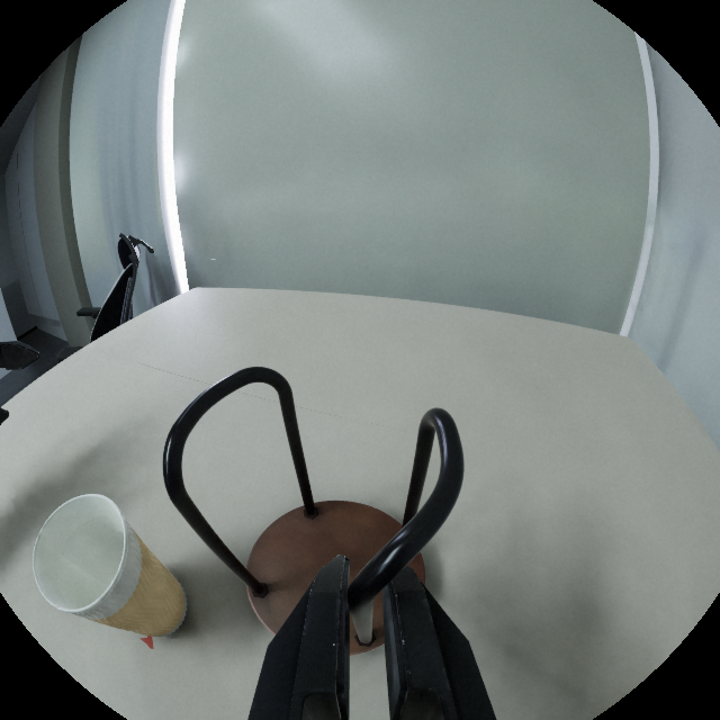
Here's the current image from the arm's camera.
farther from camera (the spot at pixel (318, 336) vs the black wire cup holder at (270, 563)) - The spot at pixel (318, 336)
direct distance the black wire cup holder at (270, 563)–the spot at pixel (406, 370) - 28 centimetres
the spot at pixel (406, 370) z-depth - 37 centimetres
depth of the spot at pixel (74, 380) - 34 centimetres
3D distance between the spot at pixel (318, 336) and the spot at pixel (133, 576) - 40 centimetres
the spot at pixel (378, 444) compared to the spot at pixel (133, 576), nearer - The spot at pixel (133, 576)
